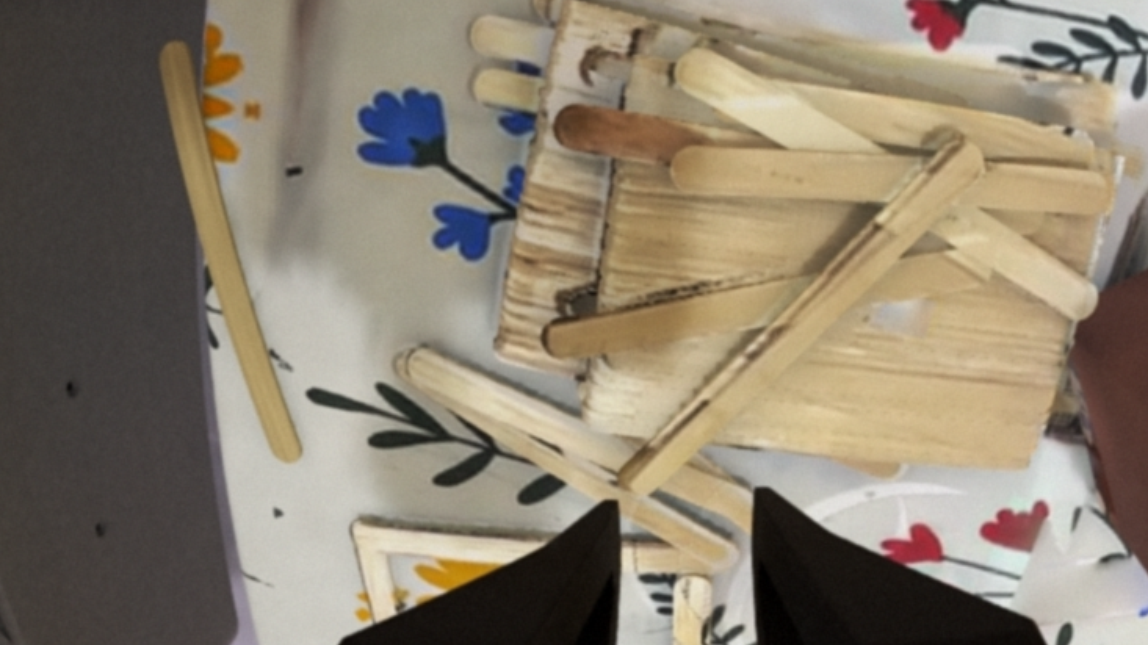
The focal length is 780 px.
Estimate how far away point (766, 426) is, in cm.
19.2
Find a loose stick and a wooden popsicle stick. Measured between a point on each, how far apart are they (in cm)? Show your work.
Loose stick: at (724, 88), depth ≈ 16.3 cm
Wooden popsicle stick: at (240, 317), depth ≈ 21.3 cm
Gap across the image ≈ 15.4 cm
Depth gap = 21.3 - 16.3 = 5.0 cm
Total distance = √(gap across the image² + depth gap²) = √(15.4² + 5.0²) = 16.2 cm
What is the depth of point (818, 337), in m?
0.185
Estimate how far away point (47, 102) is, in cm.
23.3
